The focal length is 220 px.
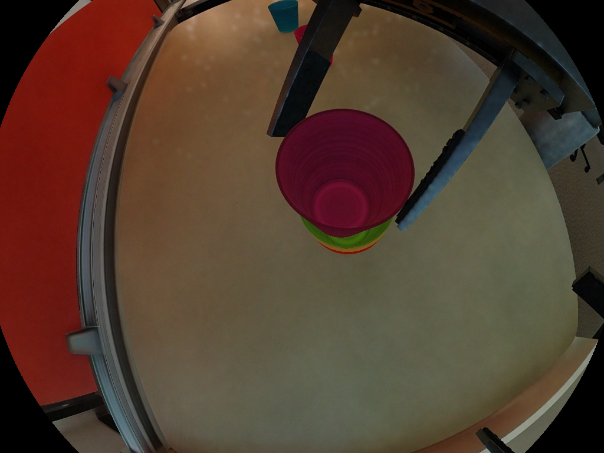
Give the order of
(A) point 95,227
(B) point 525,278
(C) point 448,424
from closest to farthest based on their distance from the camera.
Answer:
(C) point 448,424, (B) point 525,278, (A) point 95,227

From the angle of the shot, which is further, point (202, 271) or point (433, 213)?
point (202, 271)

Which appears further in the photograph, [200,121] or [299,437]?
[200,121]

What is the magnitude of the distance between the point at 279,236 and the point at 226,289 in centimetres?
10.7

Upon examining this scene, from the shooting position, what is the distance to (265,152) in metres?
0.324

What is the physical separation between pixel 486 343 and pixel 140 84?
3.472ft

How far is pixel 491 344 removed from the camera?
205mm

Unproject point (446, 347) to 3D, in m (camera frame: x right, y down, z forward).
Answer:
(0.197, 0.164, 0.220)

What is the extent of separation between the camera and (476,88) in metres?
0.302

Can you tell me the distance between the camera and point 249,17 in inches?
18.77

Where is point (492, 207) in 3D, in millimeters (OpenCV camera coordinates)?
(297, -29, 251)

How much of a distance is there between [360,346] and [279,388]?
12.5cm

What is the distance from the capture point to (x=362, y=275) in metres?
0.263

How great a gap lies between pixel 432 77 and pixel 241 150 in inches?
16.07

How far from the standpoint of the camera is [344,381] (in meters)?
0.233

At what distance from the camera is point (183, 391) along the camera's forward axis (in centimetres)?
25.4

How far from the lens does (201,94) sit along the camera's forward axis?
0.391m
